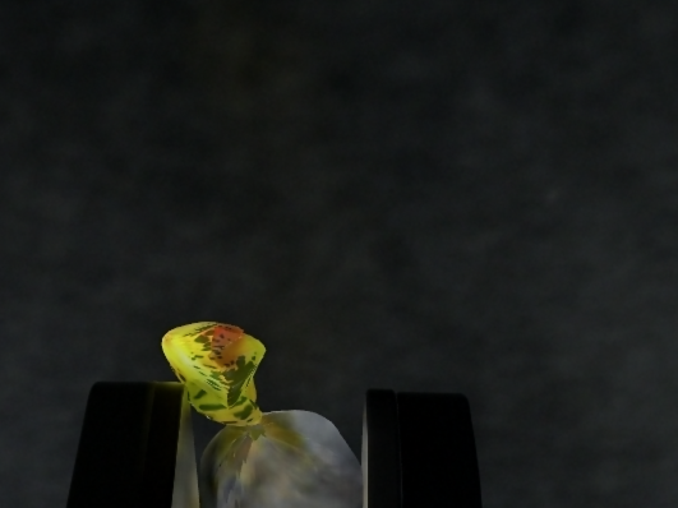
Distance of point x=483, y=443 from the lens?
4.8 inches.
Range to point x=512, y=119?
3.9 inches.
what depth is point x=307, y=366 at
4.5 inches.
what depth is point x=527, y=198 at
4.1 inches.
Find the depth of point x=670, y=287.
4.4 inches.
Say how far point x=483, y=443 is from point x=670, y=287.
1.0 inches.
How far is it from point x=384, y=309 over to point x=527, y=198?
0.7 inches.
How far do you reckon point x=307, y=366 is from point x=487, y=299?
0.7 inches.
